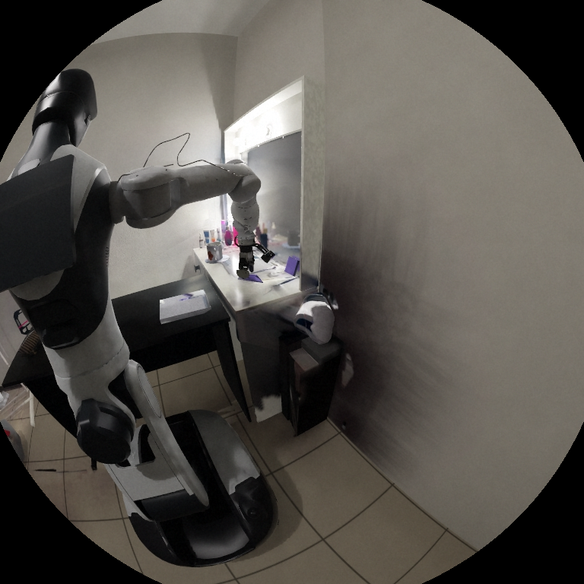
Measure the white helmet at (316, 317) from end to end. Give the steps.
Actual size ≈ 15.3 cm
Endpoints: (299, 308), (332, 325)
Apparent size = √((332 − 299)² + (325 − 308)²) = 37 px
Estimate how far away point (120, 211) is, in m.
0.331
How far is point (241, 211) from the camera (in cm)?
72.3
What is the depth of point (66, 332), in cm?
25.7
